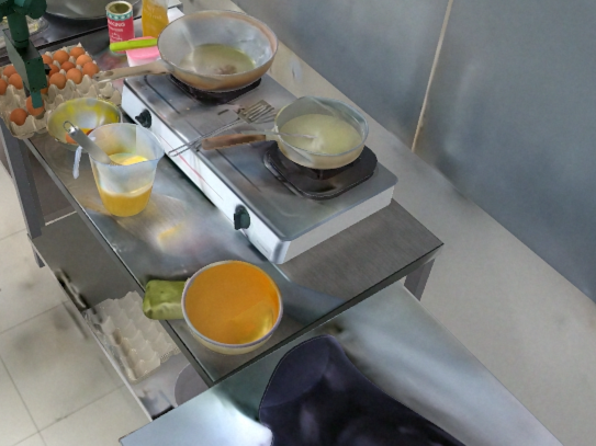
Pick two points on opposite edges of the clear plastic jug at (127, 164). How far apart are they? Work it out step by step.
Physical size ≈ 21.3 cm
Edge pixels: (125, 123), (130, 215)
Size in the image = √((130 - 125)² + (215 - 123)²) = 92 px
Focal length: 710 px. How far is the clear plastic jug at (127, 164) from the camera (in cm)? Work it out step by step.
Distance = focal length × physical size / size in the image = 710 × 21.3 / 92 = 164.4 cm
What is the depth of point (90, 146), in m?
1.506
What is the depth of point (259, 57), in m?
1.858
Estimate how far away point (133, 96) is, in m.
1.829
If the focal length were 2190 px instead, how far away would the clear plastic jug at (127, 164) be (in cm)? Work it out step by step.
Distance = focal length × physical size / size in the image = 2190 × 21.3 / 92 = 507.0 cm
